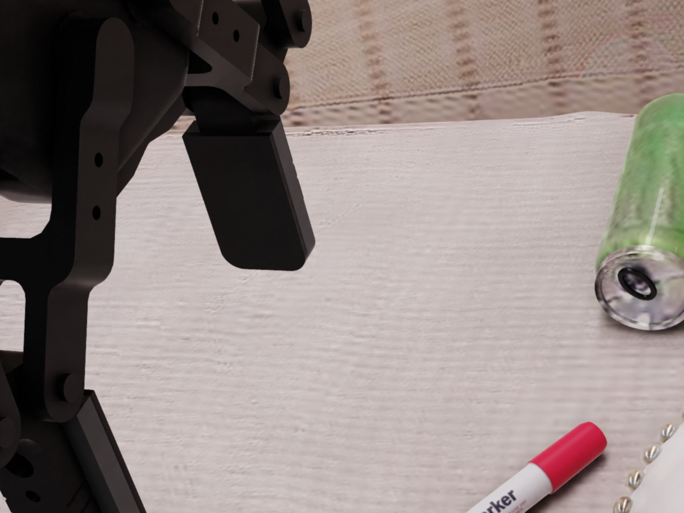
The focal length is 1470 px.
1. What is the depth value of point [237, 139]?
In camera coordinates, point [237, 139] has a depth of 0.325 m.
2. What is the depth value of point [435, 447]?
In camera coordinates, point [435, 447] has a depth of 0.725 m.
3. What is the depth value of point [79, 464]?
In camera coordinates, point [79, 464] has a depth of 0.266 m.
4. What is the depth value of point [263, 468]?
In camera coordinates, point [263, 468] has a depth of 0.734 m.
